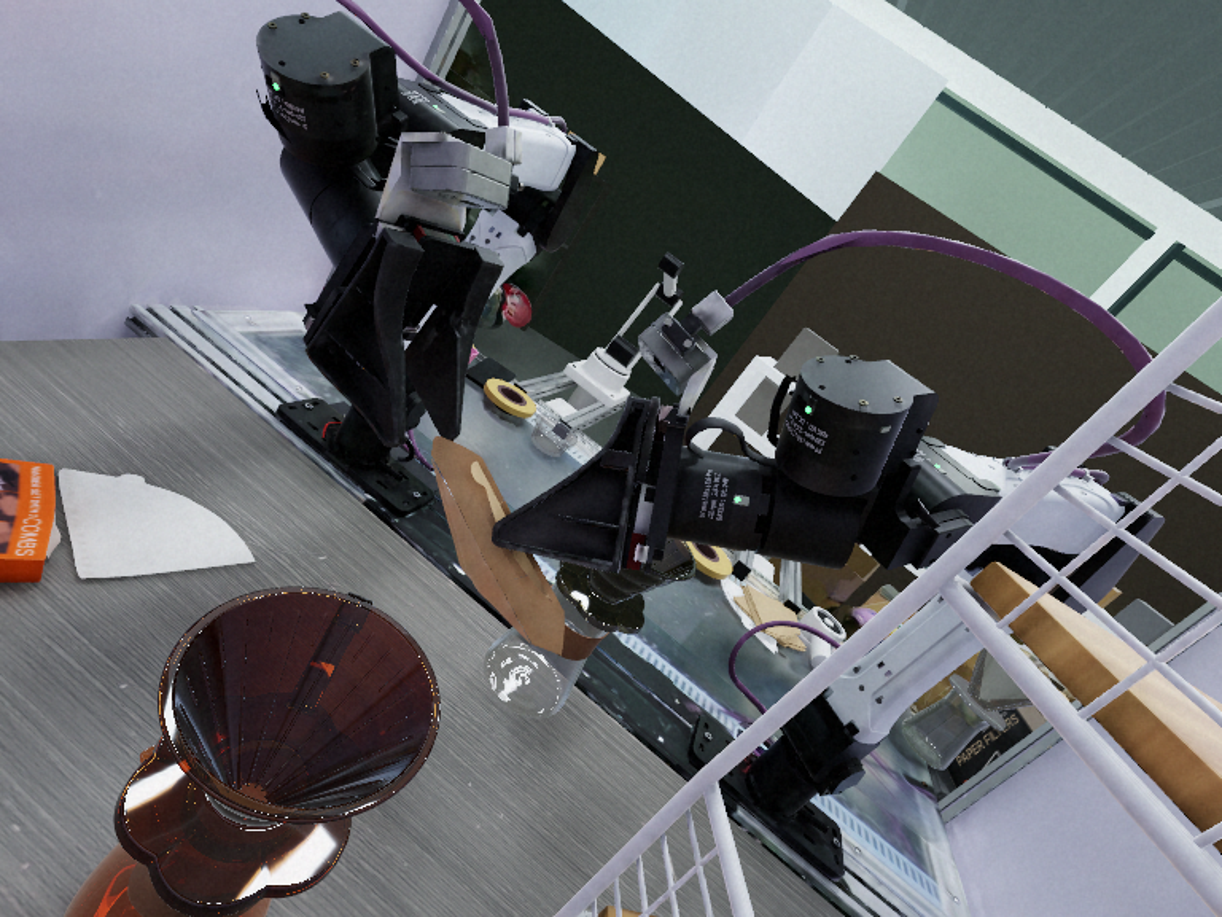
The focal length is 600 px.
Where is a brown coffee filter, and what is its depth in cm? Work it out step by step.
Location: (481, 567)
Edge pixels: (432, 439), (544, 649)
Apparent size = √((544 − 432)² + (649 − 439)²) = 238 px
Physical size ≈ 15.2 cm
Distance = focal length × physical size / apparent size = 600 × 15.2 / 238 = 38.3 cm
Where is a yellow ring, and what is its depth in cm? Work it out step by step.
Location: (517, 403)
Edge pixels: (485, 383), (532, 414)
Apparent size = √((532 − 485)² + (414 − 383)²) = 56 px
Physical size ≈ 10.0 cm
Distance = focal length × physical size / apparent size = 600 × 10.0 / 56 = 107.1 cm
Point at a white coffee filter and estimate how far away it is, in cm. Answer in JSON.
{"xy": [166, 535], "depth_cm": 49.4}
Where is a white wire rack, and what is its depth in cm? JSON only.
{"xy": [1071, 456], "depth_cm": 11.4}
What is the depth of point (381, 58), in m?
0.34
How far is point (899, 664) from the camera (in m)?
0.56
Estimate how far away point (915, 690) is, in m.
0.56
